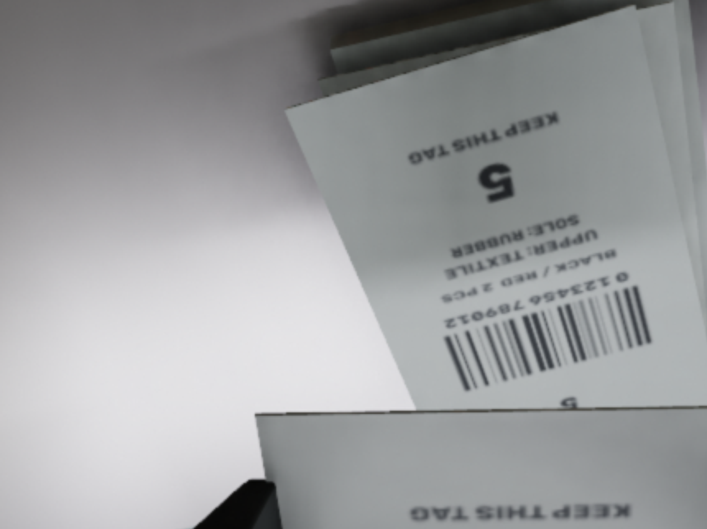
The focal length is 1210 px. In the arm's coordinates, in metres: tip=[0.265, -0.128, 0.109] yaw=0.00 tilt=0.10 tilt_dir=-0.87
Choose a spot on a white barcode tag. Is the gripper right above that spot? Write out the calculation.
White barcode tag: at (477, 248)
Spot straight below the gripper: (480, 188)
Offset right in the image ≈ 0.000 m
Offset up in the image ≈ -0.010 m
Image right, in the arm's axes = (cos(yaw), sin(yaw)) = (cos(0.00), sin(0.00)) = (1.000, 0.000)
Image up, in the arm's axes = (-sin(yaw), cos(yaw)) = (0.000, 1.000)
Move = offset right × image right + offset up × image up = 0.000 × (1.000, 0.000) + (-0.010) × (0.000, 1.000) = (0.000, -0.010) m
Goal = tip + move = (0.265, -0.128) + (0.000, -0.010) = (0.265, -0.138) m
Distance to move = √(0.000² + (-0.010)²) = 0.010 m
Lined up (within 0.02 m)? 0.010 < 0.02, so yes
